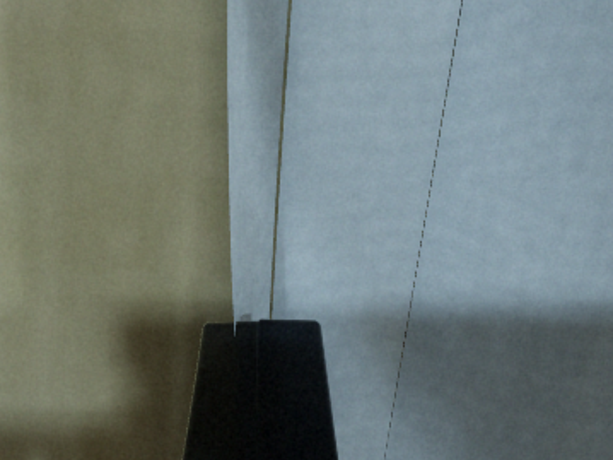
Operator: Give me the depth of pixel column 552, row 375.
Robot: About 11 cm from the camera.
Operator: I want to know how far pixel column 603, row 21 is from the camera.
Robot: Looks like 9 cm.
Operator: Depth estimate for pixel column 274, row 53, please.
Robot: Depth: 8 cm.
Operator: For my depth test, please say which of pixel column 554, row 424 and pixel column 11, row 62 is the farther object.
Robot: Pixel column 554, row 424 sits farther back.
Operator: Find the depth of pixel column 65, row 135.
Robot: Looks like 10 cm.
